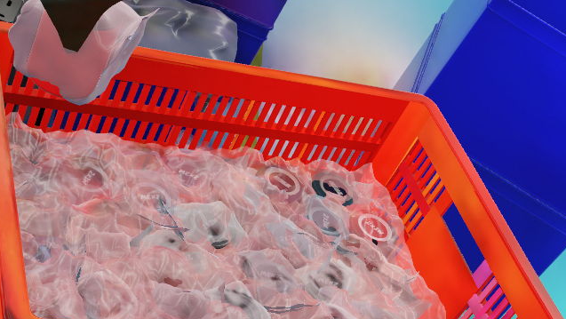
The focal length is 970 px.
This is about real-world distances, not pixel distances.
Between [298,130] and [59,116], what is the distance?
1.148 feet

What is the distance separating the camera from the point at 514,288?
1237 mm

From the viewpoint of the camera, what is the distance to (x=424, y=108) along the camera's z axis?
1451 mm

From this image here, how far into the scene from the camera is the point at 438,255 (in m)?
1.378

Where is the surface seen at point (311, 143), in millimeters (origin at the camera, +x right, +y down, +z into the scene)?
(42, -24, 1442)

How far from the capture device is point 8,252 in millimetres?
907

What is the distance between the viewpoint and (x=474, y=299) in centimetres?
129.8

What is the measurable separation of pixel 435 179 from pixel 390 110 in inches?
4.94

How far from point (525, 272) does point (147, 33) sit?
1.233 m

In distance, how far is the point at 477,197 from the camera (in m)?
1.322

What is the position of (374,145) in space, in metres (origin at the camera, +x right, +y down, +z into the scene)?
(0.141, -0.022, 1.485)

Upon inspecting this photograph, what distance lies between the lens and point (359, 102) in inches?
55.66

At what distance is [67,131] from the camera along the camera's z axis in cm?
129.2
